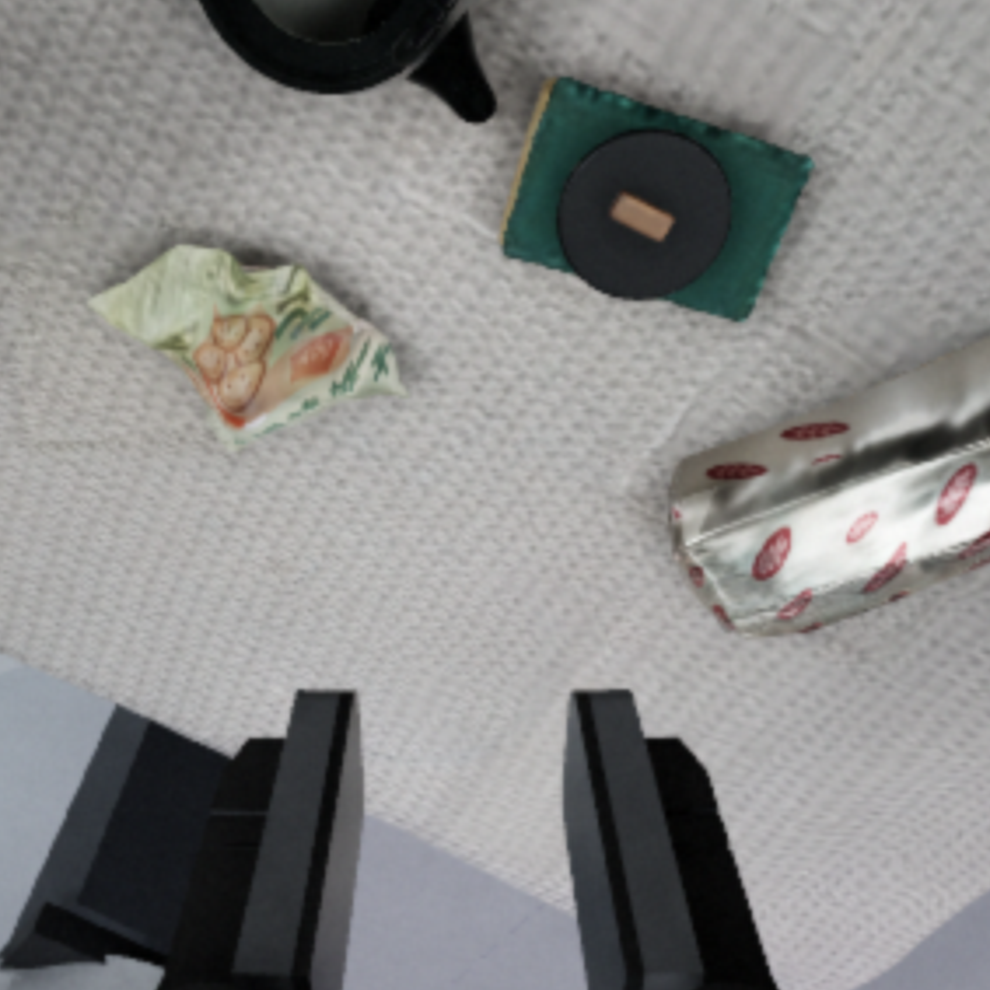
**Can you estimate how wide the kettle lid at 662,211 actually is (inches)? Format: JSON**
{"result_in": 2.3}

**Not the pixel distance, the real one: how far is the kettle lid at 662,211 from the silver foil package at 977,442 (inches)? Format: JSON**
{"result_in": 6.2}

**What's the distance from my viewpoint to the silver foil package at 977,442 (inches)? Format: JSON**
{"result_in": 15.1}

